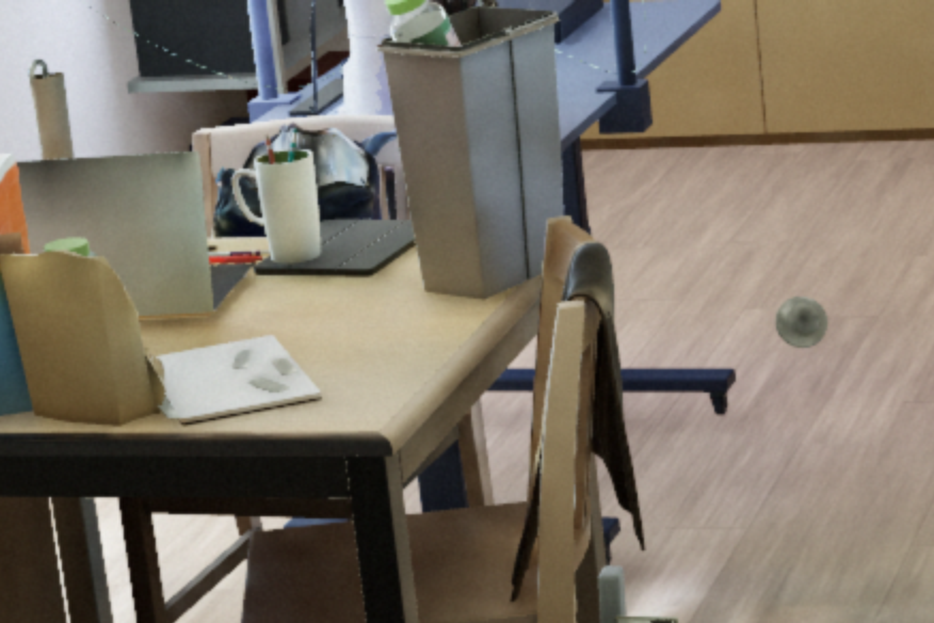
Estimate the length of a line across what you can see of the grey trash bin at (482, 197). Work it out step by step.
Physical size ~ 39.8 cm
Edge pixels: (462, 10), (517, 285)
Apparent size = sqrt((517 - 462)**2 + (285 - 10)**2) = 280 px
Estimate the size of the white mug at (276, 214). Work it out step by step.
Physical size ~ 14.8 cm
Edge pixels: (272, 164), (281, 262)
Apparent size = sqrt((281 - 272)**2 + (262 - 164)**2) = 98 px
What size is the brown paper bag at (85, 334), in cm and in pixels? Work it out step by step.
Physical size ~ 23.2 cm
Edge pixels: (66, 249), (106, 424)
Apparent size = sqrt((106 - 66)**2 + (424 - 249)**2) = 180 px
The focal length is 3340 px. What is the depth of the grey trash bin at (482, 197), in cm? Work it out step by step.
Depth = focal length * physical size / apparent size = 3340 * 39.8 / 280 = 474.8 cm
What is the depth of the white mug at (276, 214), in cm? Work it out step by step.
Depth = focal length * physical size / apparent size = 3340 * 14.8 / 98 = 504.4 cm
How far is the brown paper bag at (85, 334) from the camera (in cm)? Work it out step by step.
Depth = focal length * physical size / apparent size = 3340 * 23.2 / 180 = 430.5 cm
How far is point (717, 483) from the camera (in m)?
6.108
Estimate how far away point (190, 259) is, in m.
4.642
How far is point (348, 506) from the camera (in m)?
4.949
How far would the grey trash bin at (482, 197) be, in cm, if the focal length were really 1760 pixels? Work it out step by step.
Depth = focal length * physical size / apparent size = 1760 * 39.8 / 280 = 250.2 cm
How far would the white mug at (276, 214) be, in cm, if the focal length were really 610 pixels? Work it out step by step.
Depth = focal length * physical size / apparent size = 610 * 14.8 / 98 = 92.1 cm
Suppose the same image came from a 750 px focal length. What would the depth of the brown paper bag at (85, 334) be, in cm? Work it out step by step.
Depth = focal length * physical size / apparent size = 750 * 23.2 / 180 = 96.7 cm
